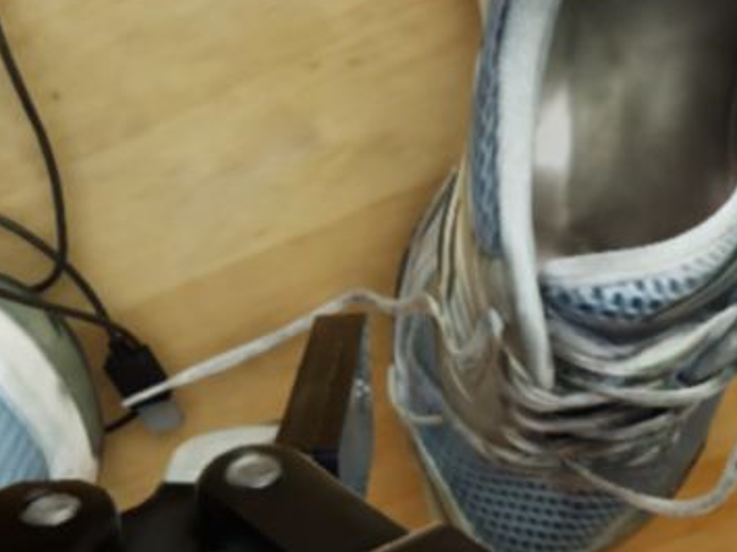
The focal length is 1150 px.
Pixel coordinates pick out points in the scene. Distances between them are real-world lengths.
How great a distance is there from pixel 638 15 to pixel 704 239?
3.29 inches

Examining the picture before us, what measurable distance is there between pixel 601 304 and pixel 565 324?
0.93 inches

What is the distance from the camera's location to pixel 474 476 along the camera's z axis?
0.33 m

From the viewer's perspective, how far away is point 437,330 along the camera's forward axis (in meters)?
0.30

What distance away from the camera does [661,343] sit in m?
0.24

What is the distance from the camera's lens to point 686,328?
9.45 inches

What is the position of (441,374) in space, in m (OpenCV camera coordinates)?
(0.019, 0.026, 0.305)

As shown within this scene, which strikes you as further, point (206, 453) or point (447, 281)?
point (447, 281)

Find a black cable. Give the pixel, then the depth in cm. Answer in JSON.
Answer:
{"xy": [127, 376], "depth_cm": 37.4}

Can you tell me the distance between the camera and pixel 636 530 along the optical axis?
346mm

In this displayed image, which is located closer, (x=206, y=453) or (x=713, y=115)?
(x=206, y=453)

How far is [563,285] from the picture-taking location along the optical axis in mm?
219

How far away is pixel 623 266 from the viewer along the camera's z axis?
0.21 metres

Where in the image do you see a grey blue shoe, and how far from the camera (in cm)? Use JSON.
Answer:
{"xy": [696, 104], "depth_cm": 29.4}

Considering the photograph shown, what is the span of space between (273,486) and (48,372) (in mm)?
256

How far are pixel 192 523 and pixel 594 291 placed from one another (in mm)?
121

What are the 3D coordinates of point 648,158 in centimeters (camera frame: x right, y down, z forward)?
(7.5, -3.1, 30.5)

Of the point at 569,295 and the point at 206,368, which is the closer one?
the point at 569,295

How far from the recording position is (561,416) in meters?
0.29
